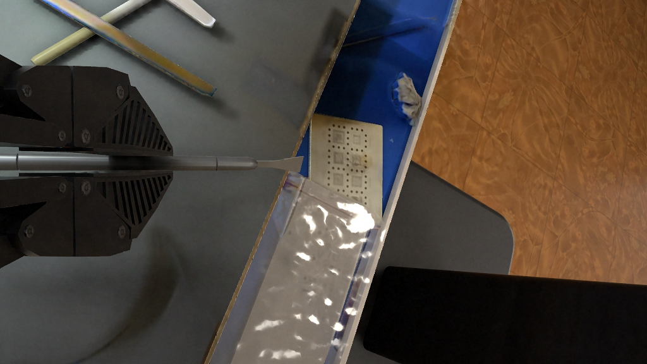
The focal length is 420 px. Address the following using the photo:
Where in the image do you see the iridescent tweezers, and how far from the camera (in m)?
[96, 28], 0.228 m

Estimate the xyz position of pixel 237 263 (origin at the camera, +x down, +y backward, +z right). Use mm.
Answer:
(50, -257, -53)

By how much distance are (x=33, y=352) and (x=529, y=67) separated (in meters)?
1.703

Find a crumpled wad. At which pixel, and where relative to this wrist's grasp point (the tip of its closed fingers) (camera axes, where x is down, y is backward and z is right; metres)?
[412, 103], offset (-0.069, -0.219, 0.174)

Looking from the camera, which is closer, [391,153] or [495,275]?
[391,153]

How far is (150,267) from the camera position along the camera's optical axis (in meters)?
0.234

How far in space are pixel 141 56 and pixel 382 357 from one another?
0.649 m

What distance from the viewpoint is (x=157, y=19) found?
0.254 meters

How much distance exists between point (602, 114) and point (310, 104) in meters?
1.870

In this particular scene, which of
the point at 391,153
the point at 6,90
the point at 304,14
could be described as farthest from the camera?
the point at 391,153

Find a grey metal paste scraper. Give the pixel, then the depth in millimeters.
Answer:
[114,162], 191 millimeters

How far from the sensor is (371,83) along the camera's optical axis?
1.376 ft

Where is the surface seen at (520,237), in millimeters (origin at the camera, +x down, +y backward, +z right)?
(187, -1409, 667)

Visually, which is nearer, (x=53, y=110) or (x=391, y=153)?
(x=53, y=110)

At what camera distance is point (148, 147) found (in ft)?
0.571

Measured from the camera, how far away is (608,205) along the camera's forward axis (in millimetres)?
1669

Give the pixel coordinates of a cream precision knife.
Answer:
[78,35]

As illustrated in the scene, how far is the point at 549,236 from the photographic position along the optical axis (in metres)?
1.478

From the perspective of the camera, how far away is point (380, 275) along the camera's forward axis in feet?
2.441

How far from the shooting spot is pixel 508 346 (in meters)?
0.479

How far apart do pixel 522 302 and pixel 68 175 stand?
496 millimetres
